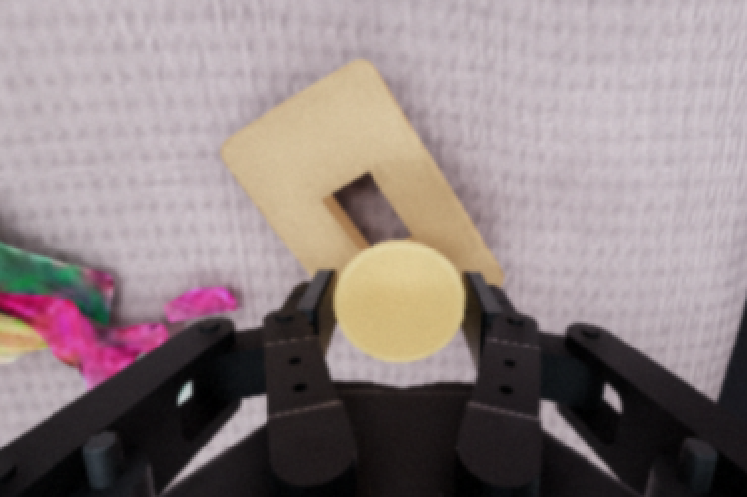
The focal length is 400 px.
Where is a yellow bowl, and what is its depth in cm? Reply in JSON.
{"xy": [397, 309], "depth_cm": 16.9}
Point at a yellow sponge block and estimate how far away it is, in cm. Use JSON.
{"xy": [292, 139], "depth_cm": 15.8}
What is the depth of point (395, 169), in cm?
16.2
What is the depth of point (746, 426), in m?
0.074
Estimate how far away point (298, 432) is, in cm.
6.0
